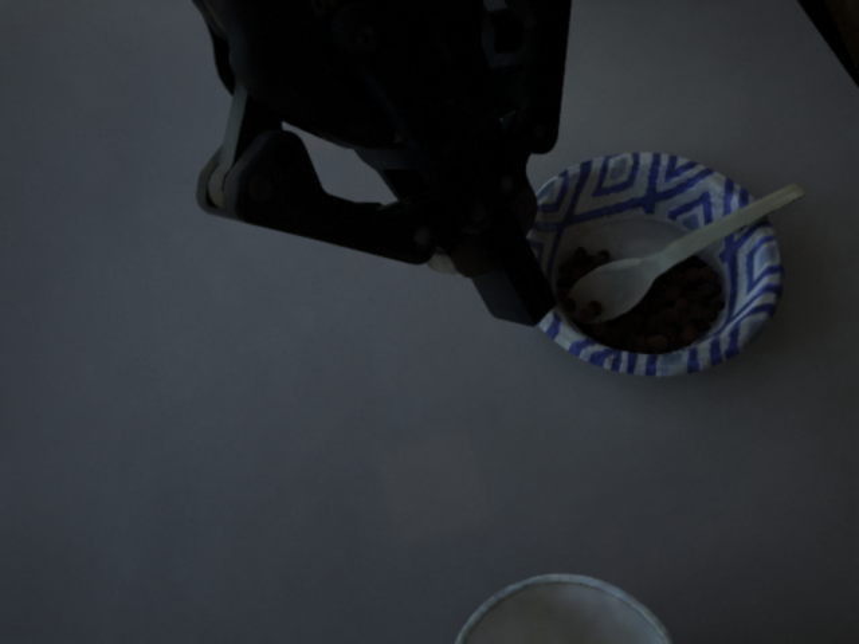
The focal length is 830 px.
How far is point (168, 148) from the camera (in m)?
0.599
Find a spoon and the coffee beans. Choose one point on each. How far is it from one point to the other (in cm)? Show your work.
Spoon: pixel (604, 295), depth ≈ 49.2 cm
Coffee beans: pixel (702, 287), depth ≈ 49.0 cm
Offset in the image plane ≈ 5.8 cm
Depth offset = 49.2 - 49.0 = 0.2 cm
Straight-line distance = sqrt(offset in the image plane^2 + depth offset^2) = sqrt(5.8^2 + 0.2^2) = 5.8 cm
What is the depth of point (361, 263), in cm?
53.4
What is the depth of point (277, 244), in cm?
54.7
